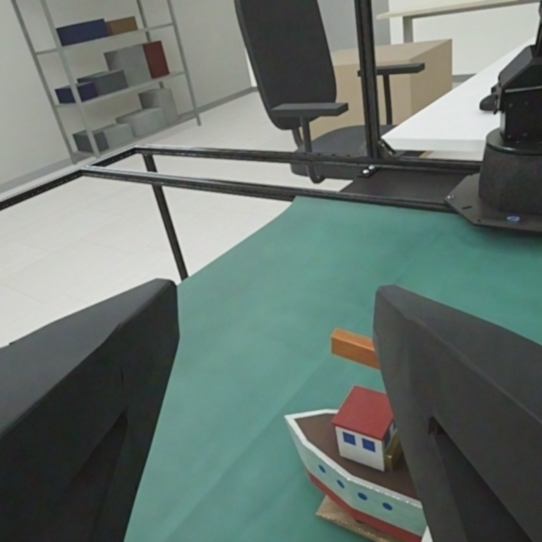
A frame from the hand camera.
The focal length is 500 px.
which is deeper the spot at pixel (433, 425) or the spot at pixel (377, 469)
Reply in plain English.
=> It's the spot at pixel (377, 469).
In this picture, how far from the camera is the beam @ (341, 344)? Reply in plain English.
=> 27.6 cm, roughly.
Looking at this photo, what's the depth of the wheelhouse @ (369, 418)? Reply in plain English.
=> I'd estimate 28.5 cm.
